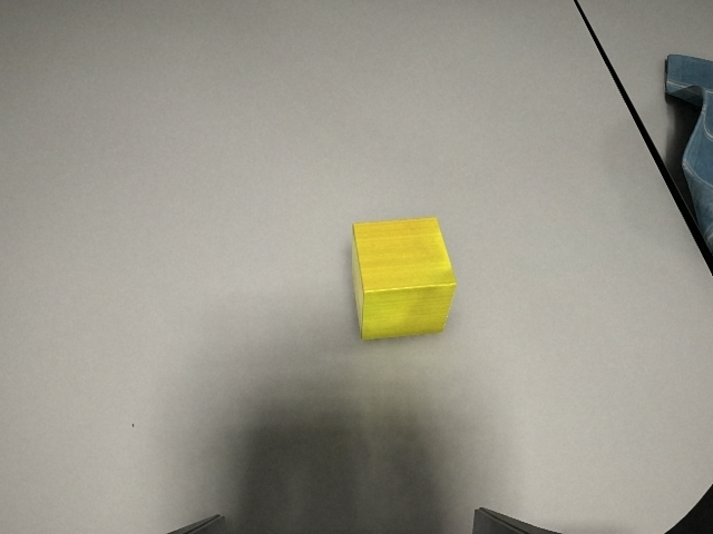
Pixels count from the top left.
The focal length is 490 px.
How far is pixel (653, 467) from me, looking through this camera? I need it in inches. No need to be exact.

About 10 in from the camera.

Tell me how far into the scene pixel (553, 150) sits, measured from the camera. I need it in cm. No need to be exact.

Roughly 41 cm from the viewpoint.

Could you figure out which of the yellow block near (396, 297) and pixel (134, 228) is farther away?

It would be pixel (134, 228).

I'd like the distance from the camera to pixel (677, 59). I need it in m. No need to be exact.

0.49 m, roughly.

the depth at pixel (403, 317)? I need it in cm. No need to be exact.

About 28 cm from the camera.

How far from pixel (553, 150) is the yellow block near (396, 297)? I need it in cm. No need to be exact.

approx 23 cm

